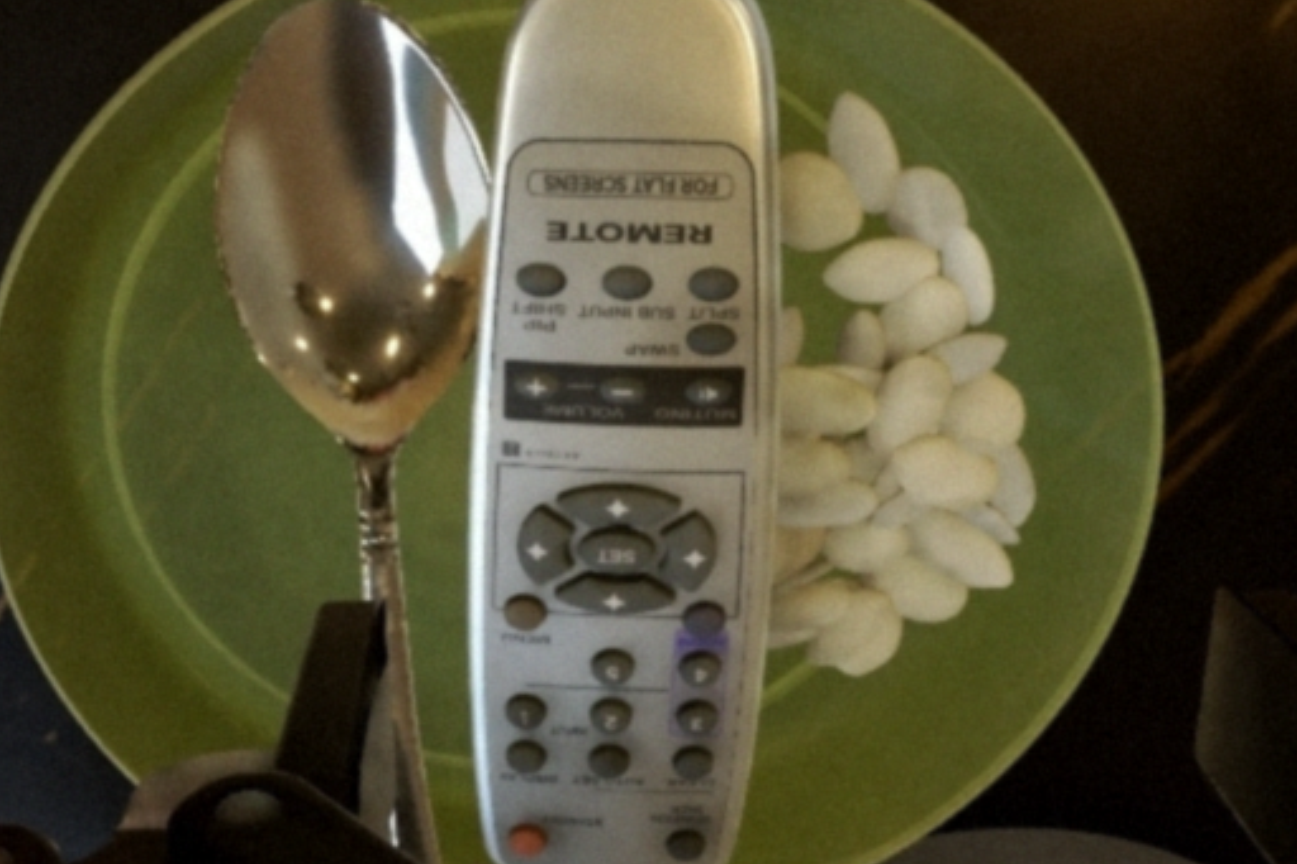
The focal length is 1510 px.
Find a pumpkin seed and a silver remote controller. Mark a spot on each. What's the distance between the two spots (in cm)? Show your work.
Pumpkin seed: pixel (860, 127), depth ≈ 22.8 cm
Silver remote controller: pixel (606, 611), depth ≈ 23.5 cm
Difference in the image plane ≈ 8.3 cm
Depth difference = 23.5 − 22.8 = 0.7 cm
Straight-line distance = √(difference in the image plane² + depth difference²) = √(8.3² + 0.7²) = 8.3 cm
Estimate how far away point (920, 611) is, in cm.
26.6
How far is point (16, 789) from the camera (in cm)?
28.9
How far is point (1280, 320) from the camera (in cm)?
25.0
